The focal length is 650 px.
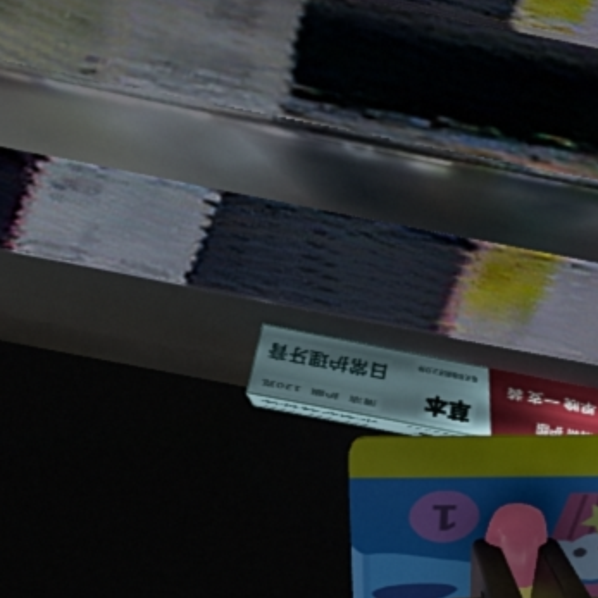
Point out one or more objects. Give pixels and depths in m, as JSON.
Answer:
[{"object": "red white toothpaste box", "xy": [426, 409], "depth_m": 0.391}]

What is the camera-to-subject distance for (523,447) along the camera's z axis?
14.1cm

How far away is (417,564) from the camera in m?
0.16

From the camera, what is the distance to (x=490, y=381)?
0.40m

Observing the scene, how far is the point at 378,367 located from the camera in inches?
15.81

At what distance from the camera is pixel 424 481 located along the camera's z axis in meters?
0.15

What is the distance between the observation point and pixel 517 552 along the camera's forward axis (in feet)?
0.46

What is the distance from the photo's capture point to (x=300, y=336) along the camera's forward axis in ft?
1.35

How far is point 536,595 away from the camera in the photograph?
140mm
